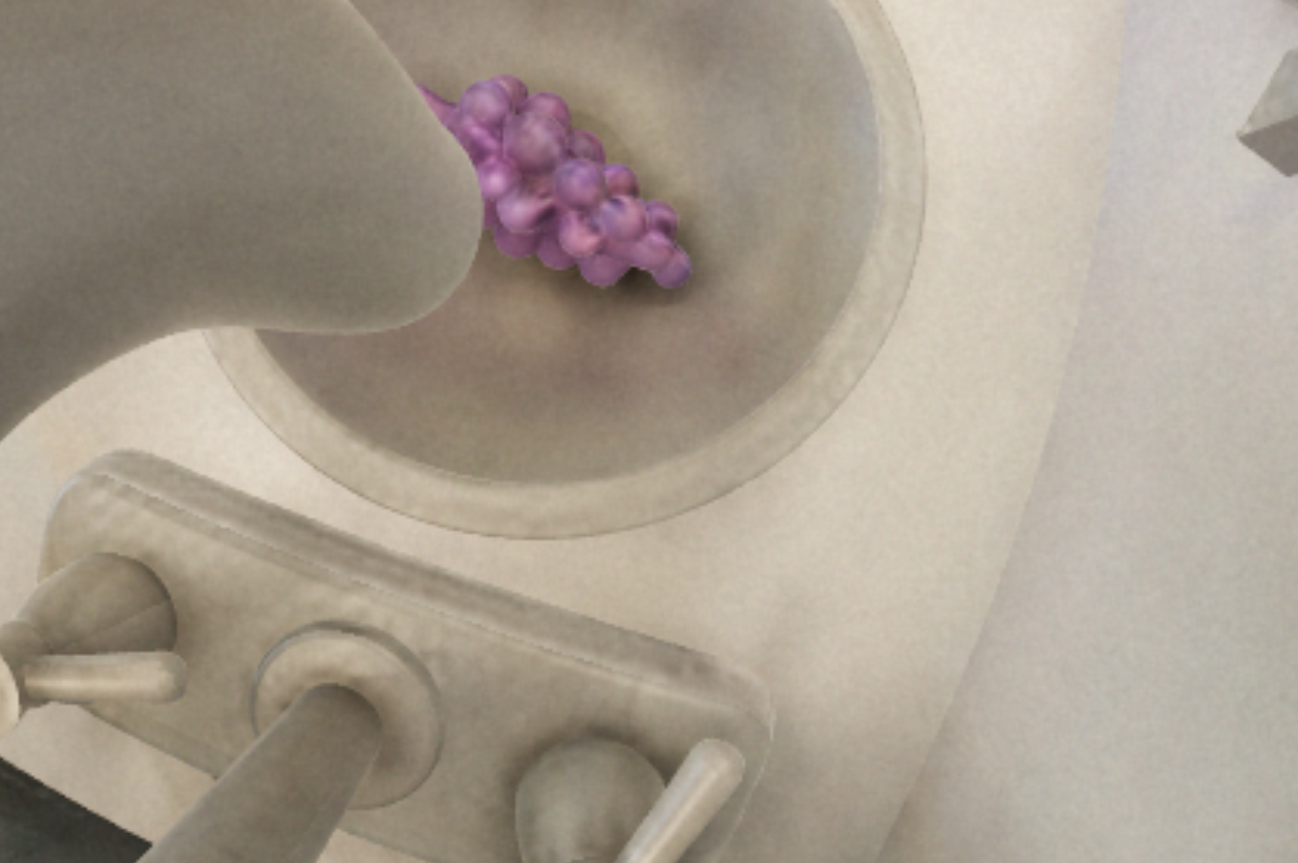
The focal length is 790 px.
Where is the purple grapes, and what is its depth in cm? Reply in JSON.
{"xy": [526, 159], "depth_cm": 17.2}
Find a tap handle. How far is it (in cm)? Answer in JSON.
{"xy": [572, 852], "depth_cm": 10.8}
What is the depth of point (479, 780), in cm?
13.9
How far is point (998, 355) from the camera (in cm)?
15.2
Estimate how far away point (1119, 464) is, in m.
0.124
